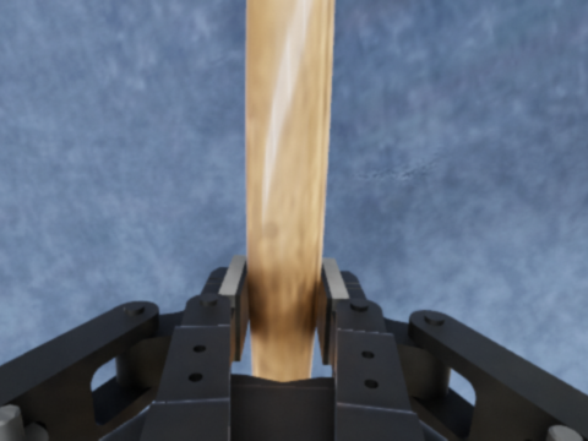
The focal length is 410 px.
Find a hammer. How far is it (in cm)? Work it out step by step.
Position in the image: (276, 292)
Edges: (246, 189), (325, 191)
Size in pixels = √((325 − 246)² + (191 − 189)²) = 79 px
True size ≈ 2.4 cm
Distance from the camera = focal length × true size ÷ size in pixels = 410 × 2.4 ÷ 79 = 12.5 cm
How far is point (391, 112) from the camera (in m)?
0.193
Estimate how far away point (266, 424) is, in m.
0.070
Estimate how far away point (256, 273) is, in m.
0.130
